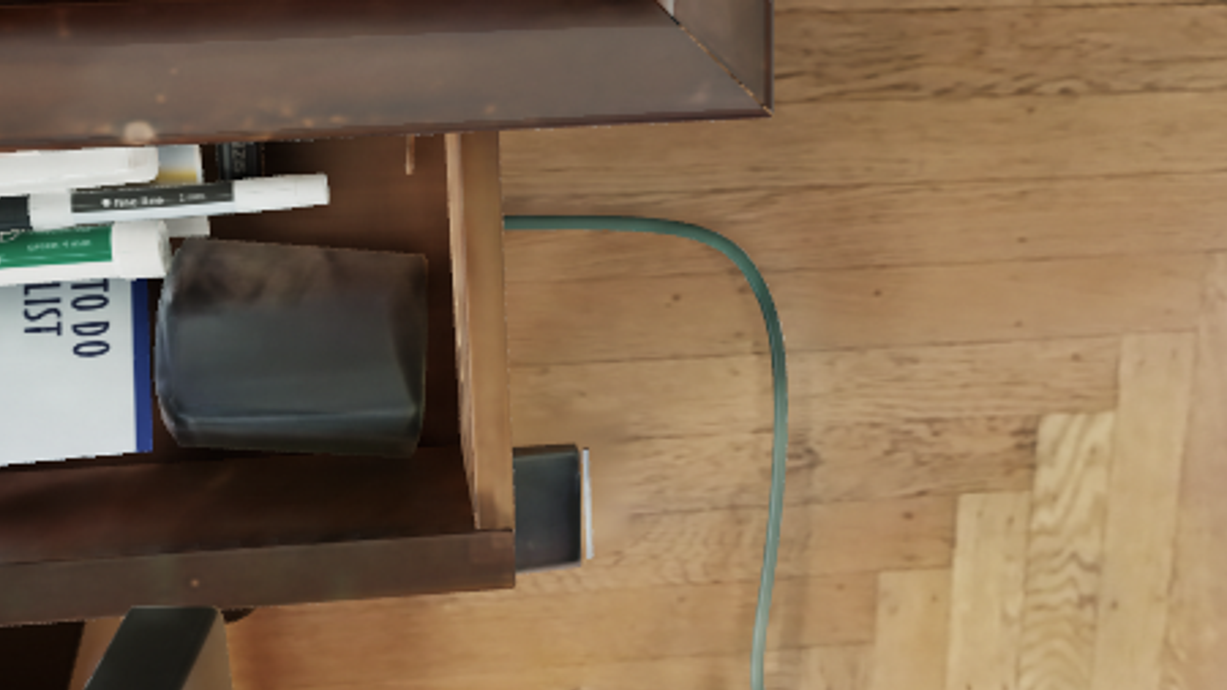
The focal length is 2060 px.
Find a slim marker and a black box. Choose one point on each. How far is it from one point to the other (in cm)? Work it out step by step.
Slim marker: pixel (162, 203), depth ~ 62.7 cm
Black box: pixel (309, 339), depth ~ 63.7 cm
Offset across the image ~ 5.9 cm
Depth offset = 63.7 - 62.7 = 1.0 cm
Straight-line distance = sqrt(offset across the image**2 + depth offset**2) = sqrt(5.9**2 + 1.0**2) = 6.0 cm
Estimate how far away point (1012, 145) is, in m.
1.267
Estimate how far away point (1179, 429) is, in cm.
136.1
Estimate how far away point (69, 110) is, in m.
0.503
